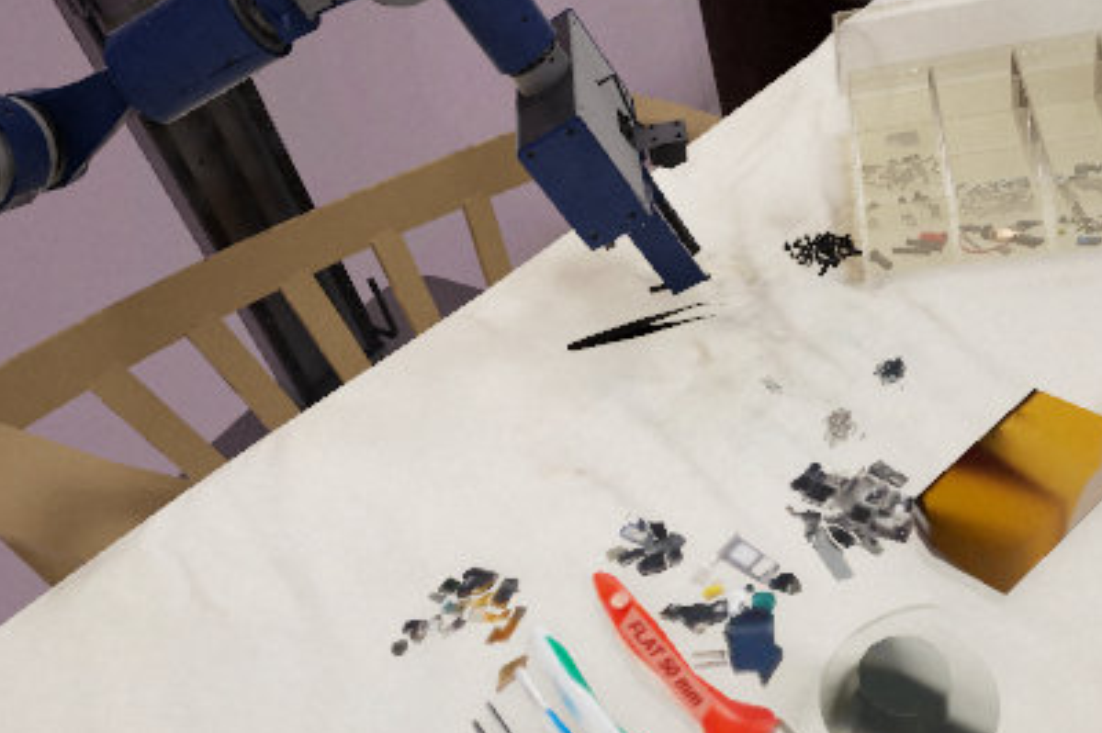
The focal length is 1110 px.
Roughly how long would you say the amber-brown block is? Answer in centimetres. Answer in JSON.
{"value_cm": 11.3}
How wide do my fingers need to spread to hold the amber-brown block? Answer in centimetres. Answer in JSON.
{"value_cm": 6.2}
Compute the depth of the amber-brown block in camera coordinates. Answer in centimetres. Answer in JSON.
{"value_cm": 55.8}
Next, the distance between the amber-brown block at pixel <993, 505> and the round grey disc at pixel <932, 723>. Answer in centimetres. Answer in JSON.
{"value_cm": 11.6}
